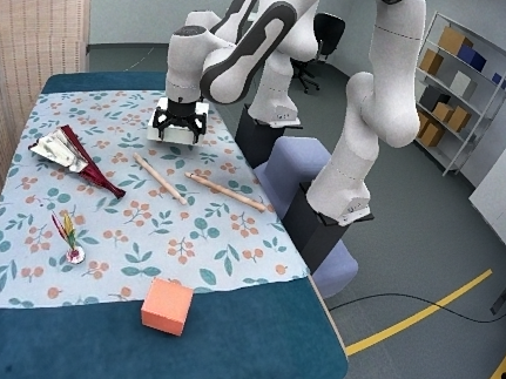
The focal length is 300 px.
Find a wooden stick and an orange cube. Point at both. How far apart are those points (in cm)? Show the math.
Wooden stick: pixel (221, 189), depth ≈ 77.6 cm
Orange cube: pixel (167, 311), depth ≈ 46.2 cm
Offset across the image ≈ 23.5 cm
Depth offset = 77.6 - 46.2 = 31.4 cm
Total distance = √(offset across the image² + depth offset²) = √(23.5² + 31.4²) = 39.2 cm
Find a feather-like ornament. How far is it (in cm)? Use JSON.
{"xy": [74, 255], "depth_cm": 54.7}
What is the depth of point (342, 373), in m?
0.496
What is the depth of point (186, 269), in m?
0.603
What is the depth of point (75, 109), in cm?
94.7
